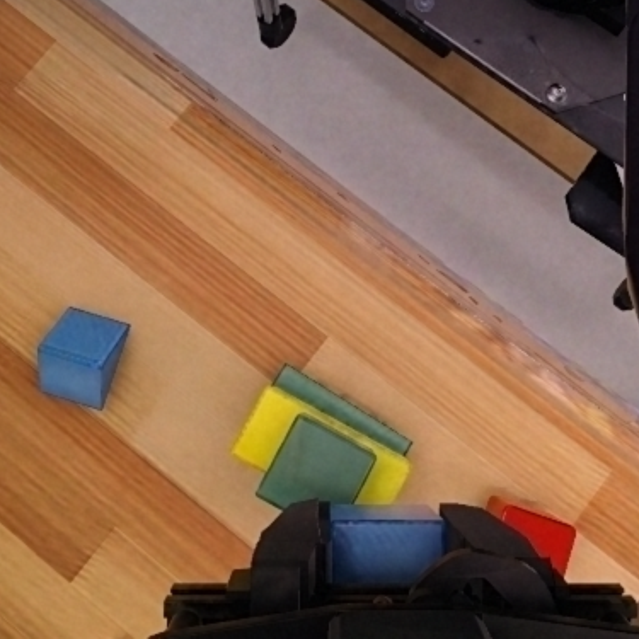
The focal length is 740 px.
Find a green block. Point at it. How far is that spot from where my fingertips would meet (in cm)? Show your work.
Where the fingertips would meet: pixel (383, 543), depth: about 20.0 cm
Green block: pixel (336, 460), depth: about 23.2 cm
Ahead = object depth - fingertip depth = 23.2 - 20.0 = 3.2 cm
Right of the fingertips: about -1.3 cm
Down from the fingertips: about -1.5 cm
Straight-line distance = sqrt(ahead^2 + right^2 + down^2) = sqrt(3.2^2 + (-1.3)^2 + (-1.5)^2) = 3.8 cm
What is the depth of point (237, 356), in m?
0.324
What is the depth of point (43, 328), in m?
0.327
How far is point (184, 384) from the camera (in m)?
0.323
